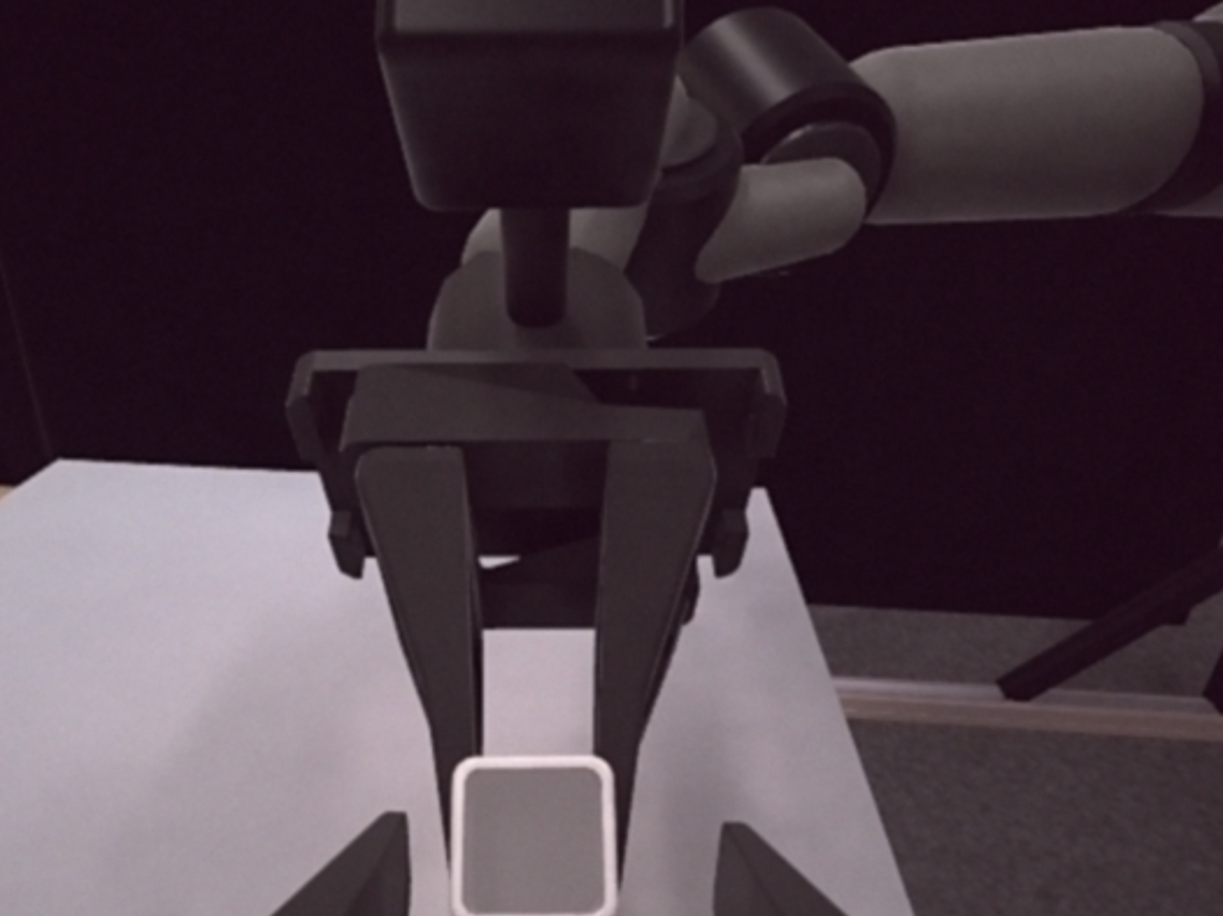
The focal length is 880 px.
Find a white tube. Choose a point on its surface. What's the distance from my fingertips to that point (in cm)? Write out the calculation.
Where the fingertips would meet: pixel (562, 853), depth ≈ 11.4 cm
White tube: pixel (566, 835), depth ≈ 11.8 cm
Forward = object depth - fingertip depth = 11.8 - 11.4 = 0.4 cm
Right of the fingertips ≈ 0.1 cm
Down from the fingertips ≈ -0.1 cm
Distance = √(forward² + right² + down²) = √(0.4² + 0.1² + (-0.1)²) = 0.4 cm
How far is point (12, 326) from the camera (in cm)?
150.9
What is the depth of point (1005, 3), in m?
1.165
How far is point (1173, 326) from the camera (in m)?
1.340
